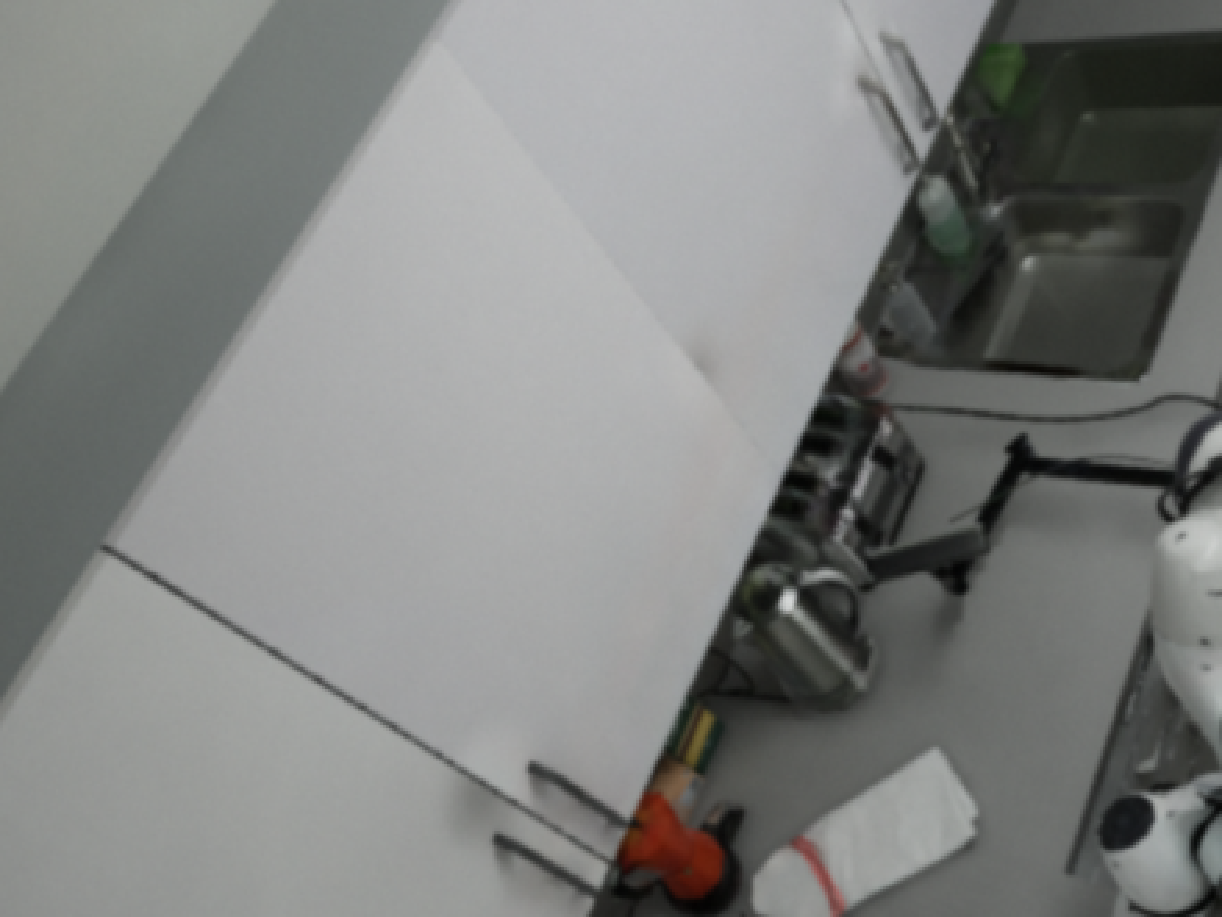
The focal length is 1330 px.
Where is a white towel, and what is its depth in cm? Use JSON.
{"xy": [834, 857], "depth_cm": 195.5}
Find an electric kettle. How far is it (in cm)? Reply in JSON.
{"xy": [809, 671], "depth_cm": 201.5}
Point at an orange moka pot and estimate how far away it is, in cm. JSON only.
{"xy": [651, 826], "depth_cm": 188.0}
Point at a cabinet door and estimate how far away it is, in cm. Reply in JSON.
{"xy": [437, 298], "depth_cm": 124.1}
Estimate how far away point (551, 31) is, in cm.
131.2
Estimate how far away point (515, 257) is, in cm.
131.3
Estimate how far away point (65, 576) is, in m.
1.031
